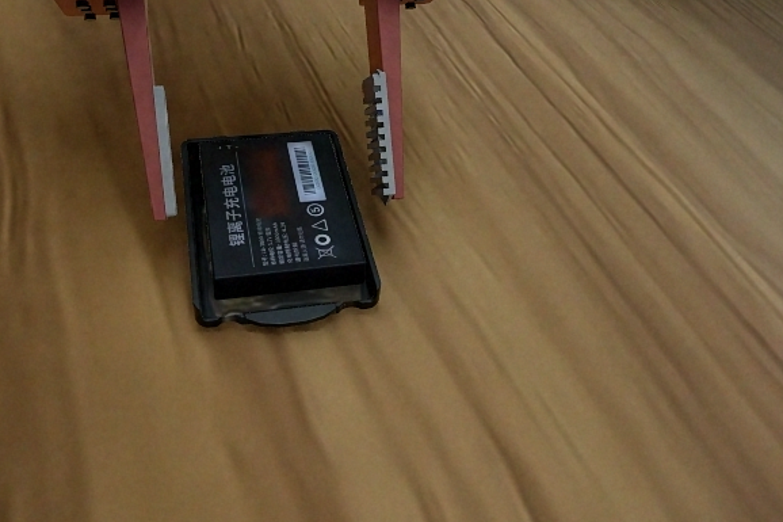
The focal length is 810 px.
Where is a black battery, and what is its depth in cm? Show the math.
Pixel: (272, 239)
Endpoints: (207, 221), (350, 206)
Size in the image = sqrt((350 - 207)^2 + (221 - 206)^2) = 144 px
Actual size ≈ 4.9 cm
Distance from the camera = focal length * actual size / size in the image = 810 * 4.9 / 144 = 27.6 cm
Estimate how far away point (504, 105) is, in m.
0.356
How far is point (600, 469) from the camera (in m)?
0.230
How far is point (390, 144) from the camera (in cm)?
26.8
